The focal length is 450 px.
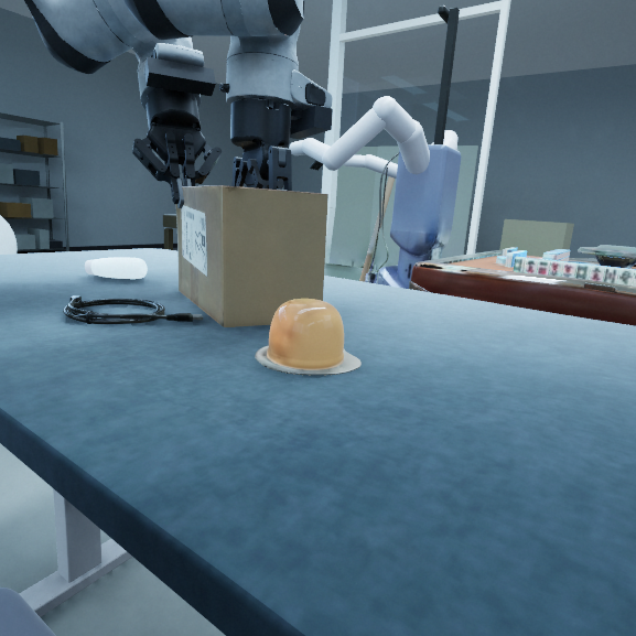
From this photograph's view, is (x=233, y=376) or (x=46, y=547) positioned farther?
(x=46, y=547)

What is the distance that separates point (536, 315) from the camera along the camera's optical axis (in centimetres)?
71.2

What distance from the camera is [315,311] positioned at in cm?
40.1

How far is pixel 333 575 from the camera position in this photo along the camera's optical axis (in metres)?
0.182

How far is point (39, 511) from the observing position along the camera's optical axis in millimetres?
1282

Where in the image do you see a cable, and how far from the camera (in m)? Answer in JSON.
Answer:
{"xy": [78, 316], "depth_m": 0.497}

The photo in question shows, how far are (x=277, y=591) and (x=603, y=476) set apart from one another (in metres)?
0.205

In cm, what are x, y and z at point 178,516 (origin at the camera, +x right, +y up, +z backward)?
(-6.4, -9.0, -20.8)

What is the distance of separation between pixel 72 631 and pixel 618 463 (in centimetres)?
111.4

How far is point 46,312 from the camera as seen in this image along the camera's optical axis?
1.743ft

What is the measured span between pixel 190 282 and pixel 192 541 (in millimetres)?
486

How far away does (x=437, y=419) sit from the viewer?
32.7cm

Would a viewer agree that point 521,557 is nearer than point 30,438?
Yes

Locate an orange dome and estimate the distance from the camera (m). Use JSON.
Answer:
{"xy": [309, 352], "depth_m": 0.397}

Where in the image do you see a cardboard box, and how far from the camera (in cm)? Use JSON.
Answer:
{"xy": [267, 262], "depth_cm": 52.4}

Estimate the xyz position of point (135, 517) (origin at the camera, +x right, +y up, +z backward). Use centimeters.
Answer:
(-8.4, -9.1, -20.8)

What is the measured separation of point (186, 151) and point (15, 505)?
4.031ft

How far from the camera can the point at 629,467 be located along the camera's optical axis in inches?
11.11

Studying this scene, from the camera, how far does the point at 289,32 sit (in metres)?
0.494

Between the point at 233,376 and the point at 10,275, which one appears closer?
the point at 233,376
